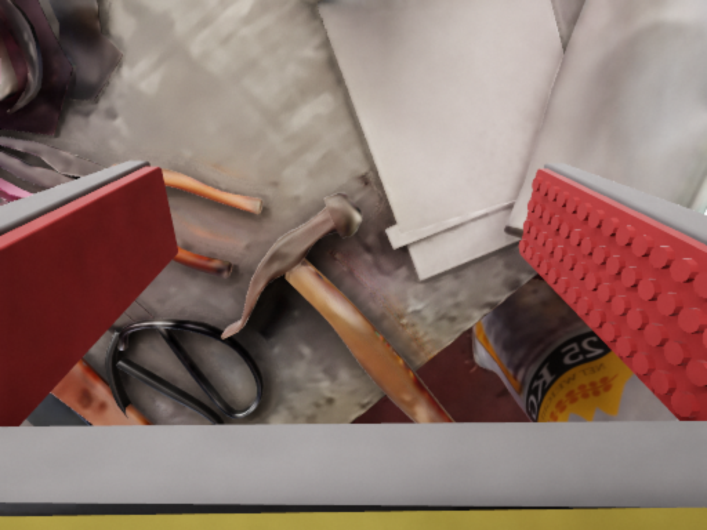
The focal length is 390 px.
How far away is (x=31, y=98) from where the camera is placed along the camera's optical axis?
0.804ft

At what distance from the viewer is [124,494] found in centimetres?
1.9

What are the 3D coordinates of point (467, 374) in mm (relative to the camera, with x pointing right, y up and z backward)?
(344, -332, -1184)

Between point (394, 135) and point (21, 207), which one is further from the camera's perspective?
point (394, 135)

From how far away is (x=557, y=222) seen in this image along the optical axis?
0.079m

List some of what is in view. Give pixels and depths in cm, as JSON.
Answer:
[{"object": "wooden handled hammer", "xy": [290, 244], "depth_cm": 26.6}, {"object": "white card", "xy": [452, 251], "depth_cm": 30.4}]

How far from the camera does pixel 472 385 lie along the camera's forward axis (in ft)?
3.911

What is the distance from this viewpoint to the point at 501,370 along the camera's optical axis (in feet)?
3.222

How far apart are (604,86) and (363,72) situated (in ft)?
0.491

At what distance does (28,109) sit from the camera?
0.834 feet

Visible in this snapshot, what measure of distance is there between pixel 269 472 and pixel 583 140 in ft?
0.910

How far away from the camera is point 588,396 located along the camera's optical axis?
701mm

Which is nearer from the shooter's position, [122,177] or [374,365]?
[122,177]

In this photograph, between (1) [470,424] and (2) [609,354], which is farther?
(2) [609,354]

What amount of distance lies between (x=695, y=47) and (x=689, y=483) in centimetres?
23.7

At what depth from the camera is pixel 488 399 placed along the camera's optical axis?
1.206 meters

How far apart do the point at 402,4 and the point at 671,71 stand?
0.541 feet

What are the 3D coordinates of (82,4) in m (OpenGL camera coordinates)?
(-0.170, 0.163, -0.246)
